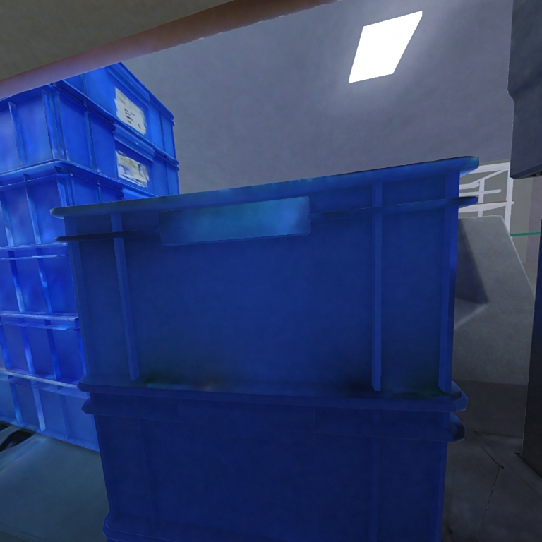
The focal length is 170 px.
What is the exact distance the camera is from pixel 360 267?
13.0 cm

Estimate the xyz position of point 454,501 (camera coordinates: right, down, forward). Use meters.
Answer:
(0.252, 0.316, 0.228)

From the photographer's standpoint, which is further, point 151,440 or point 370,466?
point 151,440

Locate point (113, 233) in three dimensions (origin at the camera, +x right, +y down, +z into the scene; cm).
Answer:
(-13.3, -3.2, 14.1)

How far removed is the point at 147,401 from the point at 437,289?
0.28 m

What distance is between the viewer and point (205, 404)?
14.7cm

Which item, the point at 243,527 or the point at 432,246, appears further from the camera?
the point at 243,527

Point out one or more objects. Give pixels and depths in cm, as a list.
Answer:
- stacked blue crates (128,94): 49.2 cm

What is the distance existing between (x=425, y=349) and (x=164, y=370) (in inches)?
9.01

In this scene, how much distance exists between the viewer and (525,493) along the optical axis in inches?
9.12

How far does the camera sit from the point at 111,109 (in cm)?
44.8

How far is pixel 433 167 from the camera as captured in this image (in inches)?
4.27

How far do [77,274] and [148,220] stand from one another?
3.53 inches

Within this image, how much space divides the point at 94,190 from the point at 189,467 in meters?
0.58

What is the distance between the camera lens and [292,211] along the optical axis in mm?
121

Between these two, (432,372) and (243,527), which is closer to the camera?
(432,372)

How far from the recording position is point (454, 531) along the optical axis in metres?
0.20

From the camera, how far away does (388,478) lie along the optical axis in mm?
144
